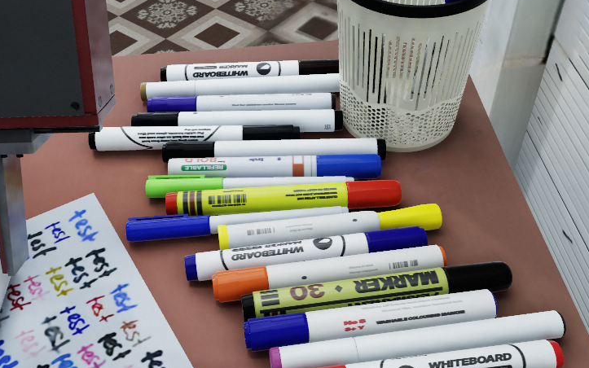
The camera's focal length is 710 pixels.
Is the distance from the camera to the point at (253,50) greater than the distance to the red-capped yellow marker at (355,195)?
yes

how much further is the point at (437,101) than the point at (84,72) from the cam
13.3cm, approximately.

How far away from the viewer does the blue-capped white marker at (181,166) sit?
Roughly 46.2cm.

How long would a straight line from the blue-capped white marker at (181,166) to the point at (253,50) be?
Roughly 15.4cm.

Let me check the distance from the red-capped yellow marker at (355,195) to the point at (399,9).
I'd say 11.5cm.

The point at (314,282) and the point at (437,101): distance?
Estimated: 14.7cm.

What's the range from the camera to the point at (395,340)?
Estimated at 37.3cm.

